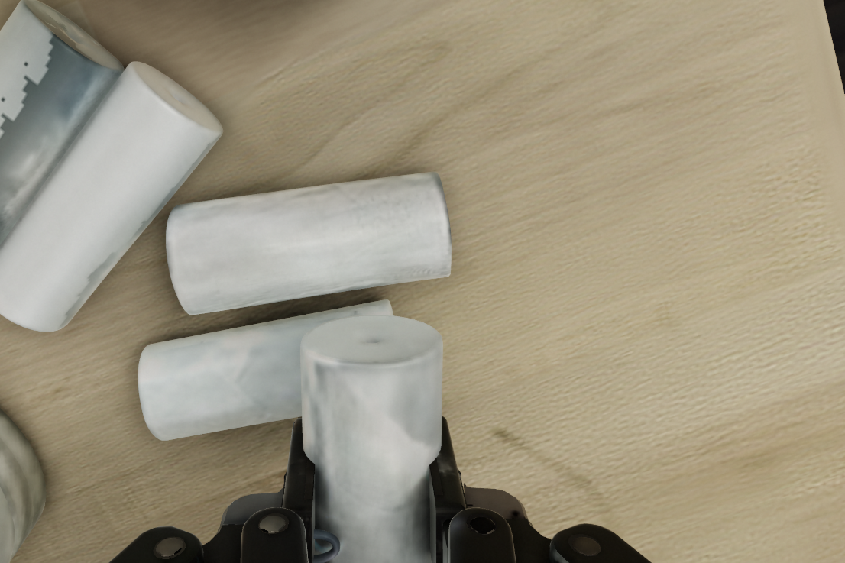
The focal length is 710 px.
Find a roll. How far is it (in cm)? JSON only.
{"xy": [397, 224], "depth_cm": 19.9}
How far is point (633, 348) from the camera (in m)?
0.242
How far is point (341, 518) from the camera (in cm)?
15.6
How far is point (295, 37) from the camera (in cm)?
21.4
